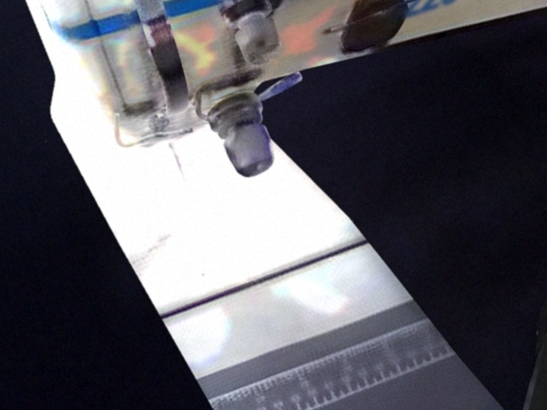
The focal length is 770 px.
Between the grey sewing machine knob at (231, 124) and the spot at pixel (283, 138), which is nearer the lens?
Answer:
the grey sewing machine knob at (231, 124)
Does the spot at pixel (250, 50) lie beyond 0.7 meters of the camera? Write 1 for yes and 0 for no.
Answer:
0
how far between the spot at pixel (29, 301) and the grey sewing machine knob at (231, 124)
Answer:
0.184 meters
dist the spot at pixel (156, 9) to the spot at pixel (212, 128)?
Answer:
0.108 meters
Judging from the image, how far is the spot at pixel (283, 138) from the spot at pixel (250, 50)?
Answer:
0.211 meters
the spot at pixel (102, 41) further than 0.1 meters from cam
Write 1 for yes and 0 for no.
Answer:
1
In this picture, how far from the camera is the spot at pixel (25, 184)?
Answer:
0.475 meters
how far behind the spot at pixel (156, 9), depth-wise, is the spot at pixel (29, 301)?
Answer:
0.198 meters
